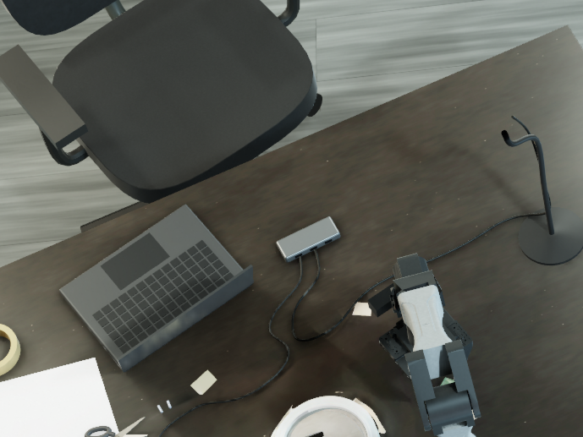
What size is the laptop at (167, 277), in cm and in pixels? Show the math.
True size ~ 28.6 cm
Endpoints: (90, 332), (219, 242)
Apparent size = sqrt((219 - 90)**2 + (332 - 242)**2) = 157 px
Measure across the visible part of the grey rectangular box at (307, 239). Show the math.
True size ~ 11.0 cm
Endpoints: (280, 252), (335, 226)
Apparent size = sqrt((335 - 280)**2 + (252 - 226)**2) = 61 px
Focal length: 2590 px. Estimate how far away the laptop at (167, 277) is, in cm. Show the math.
Depth = focal length * true size / apparent size = 2590 * 28.6 / 157 = 471.8 cm
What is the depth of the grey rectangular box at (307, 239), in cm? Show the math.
Depth = focal length * true size / apparent size = 2590 * 11.0 / 61 = 467.0 cm
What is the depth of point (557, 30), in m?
4.838
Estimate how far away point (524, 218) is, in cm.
461.8
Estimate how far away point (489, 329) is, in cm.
450.3
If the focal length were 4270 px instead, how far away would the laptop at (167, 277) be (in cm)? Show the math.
Depth = focal length * true size / apparent size = 4270 * 28.6 / 157 = 777.8 cm
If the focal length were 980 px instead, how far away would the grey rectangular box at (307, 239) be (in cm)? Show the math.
Depth = focal length * true size / apparent size = 980 * 11.0 / 61 = 176.7 cm
